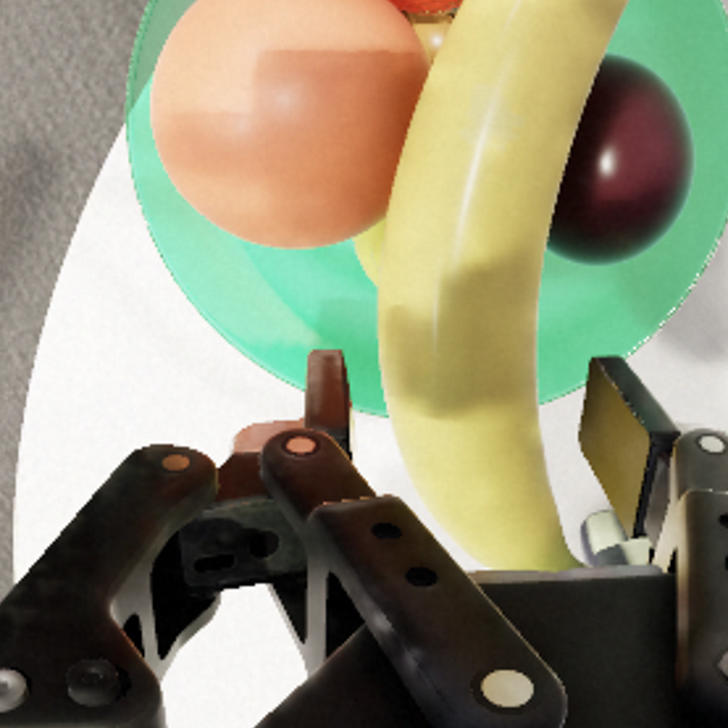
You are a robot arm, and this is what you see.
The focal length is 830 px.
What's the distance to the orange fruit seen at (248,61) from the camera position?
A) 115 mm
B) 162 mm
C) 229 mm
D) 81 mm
B) 162 mm

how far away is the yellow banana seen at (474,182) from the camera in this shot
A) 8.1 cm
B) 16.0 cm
B) 16.0 cm

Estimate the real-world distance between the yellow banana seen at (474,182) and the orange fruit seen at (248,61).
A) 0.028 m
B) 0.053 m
B) 0.053 m

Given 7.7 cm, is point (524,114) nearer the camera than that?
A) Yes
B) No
B) No

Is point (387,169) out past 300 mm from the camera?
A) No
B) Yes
A) No

